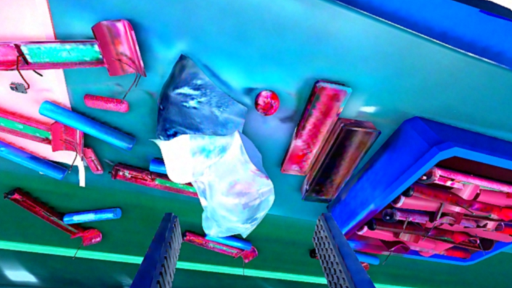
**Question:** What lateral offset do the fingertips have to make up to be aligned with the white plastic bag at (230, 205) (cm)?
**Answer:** Measured sideways from the fingers, the position of the white plastic bag at (230, 205) is 1.3 centimetres to the left.

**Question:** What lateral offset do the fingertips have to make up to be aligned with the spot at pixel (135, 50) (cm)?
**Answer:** Measured sideways from the fingers, the position of the spot at pixel (135, 50) is 14.0 centimetres to the left.

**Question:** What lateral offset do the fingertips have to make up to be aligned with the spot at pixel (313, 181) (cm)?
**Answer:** Measured sideways from the fingers, the position of the spot at pixel (313, 181) is 15.0 centimetres to the right.

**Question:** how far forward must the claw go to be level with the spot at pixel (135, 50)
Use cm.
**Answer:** To be level with the spot at pixel (135, 50), the gripper must still advance 23.0 centimetres.

